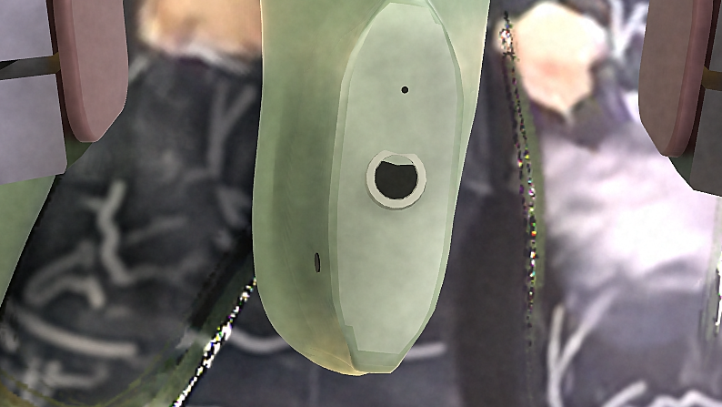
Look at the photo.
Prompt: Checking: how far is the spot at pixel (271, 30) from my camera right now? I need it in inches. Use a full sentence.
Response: The camera sees the spot at pixel (271, 30) at a depth of 9.7 in.

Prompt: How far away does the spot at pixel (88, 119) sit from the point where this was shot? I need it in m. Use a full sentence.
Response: The range from the camera to the spot at pixel (88, 119) is 0.126 m.

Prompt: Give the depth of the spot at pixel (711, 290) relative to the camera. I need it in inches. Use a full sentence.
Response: Relative to the camera, the spot at pixel (711, 290) sits at a depth of 11.7 in.

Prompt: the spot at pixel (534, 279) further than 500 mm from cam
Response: Nope

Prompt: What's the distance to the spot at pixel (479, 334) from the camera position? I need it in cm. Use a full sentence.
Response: From the lens, the spot at pixel (479, 334) is about 28.5 cm away.

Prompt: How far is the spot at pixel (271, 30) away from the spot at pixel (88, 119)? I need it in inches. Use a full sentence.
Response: The distance separating the spot at pixel (271, 30) and the spot at pixel (88, 119) is roughly 5.0 in.

